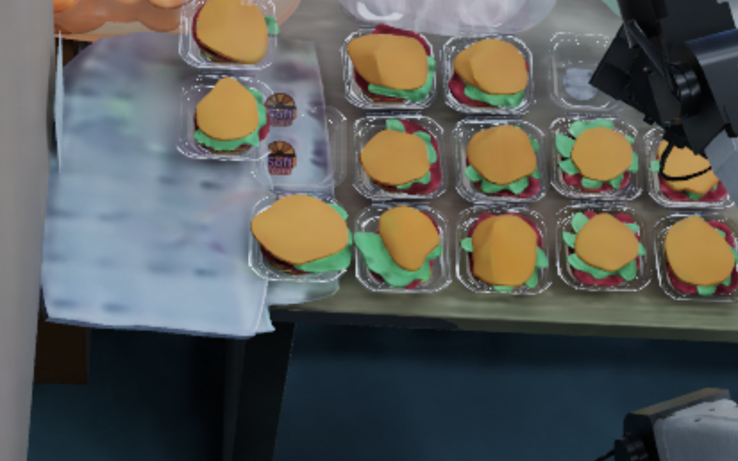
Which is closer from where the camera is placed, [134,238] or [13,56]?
[13,56]

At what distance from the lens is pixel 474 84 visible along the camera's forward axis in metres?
1.655

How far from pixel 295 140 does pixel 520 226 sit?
20.6 cm

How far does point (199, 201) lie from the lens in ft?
5.241

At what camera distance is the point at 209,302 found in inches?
61.34

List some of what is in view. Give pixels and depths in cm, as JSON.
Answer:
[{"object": "foam burger", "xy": [238, 27], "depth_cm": 163.1}]

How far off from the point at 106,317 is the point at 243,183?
0.539ft

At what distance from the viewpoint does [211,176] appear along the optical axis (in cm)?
161.0

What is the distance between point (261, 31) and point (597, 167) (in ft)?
1.006

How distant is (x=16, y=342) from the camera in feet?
4.363

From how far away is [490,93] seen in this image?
165.4 centimetres

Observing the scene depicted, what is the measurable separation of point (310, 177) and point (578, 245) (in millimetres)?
232

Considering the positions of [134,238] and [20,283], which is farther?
[134,238]

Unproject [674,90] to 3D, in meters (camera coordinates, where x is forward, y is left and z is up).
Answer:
(1.164, -0.185, 0.085)

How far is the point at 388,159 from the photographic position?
1615 mm

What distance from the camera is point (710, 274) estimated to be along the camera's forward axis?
5.263 ft

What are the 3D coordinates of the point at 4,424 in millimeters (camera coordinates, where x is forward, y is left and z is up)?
(1257, 233, -124)

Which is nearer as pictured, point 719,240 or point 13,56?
point 13,56
